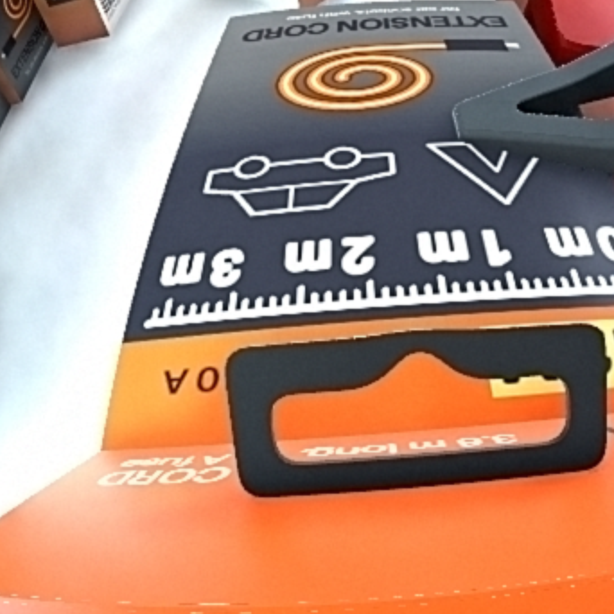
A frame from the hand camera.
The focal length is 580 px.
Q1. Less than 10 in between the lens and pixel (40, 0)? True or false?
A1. false

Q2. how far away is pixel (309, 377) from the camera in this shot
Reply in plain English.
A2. The camera is separated from pixel (309, 377) by 2.4 in.

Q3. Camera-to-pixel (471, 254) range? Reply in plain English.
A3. Relative to the camera, pixel (471, 254) sits at a depth of 4.2 in.

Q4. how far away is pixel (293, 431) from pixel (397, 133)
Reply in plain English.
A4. Pixel (397, 133) and pixel (293, 431) sit about 3.1 in from each other.

